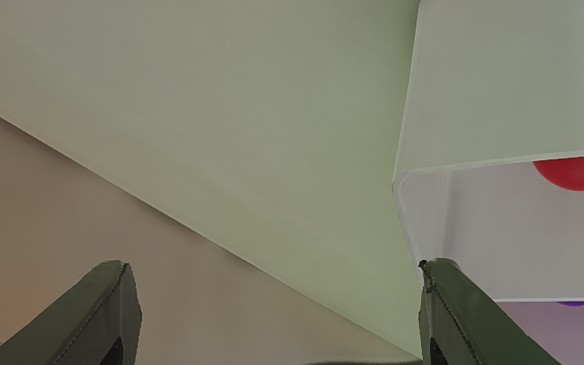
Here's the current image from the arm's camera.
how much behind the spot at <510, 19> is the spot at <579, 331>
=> Roughly 0.085 m
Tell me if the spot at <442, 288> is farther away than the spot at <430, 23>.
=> No
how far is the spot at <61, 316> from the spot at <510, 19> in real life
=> Roughly 0.163 m
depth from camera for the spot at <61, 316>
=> Roughly 0.099 m
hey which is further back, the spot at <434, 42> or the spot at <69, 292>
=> The spot at <434, 42>
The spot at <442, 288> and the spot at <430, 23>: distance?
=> Roughly 0.134 m
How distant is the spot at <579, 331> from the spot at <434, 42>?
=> Roughly 0.152 m
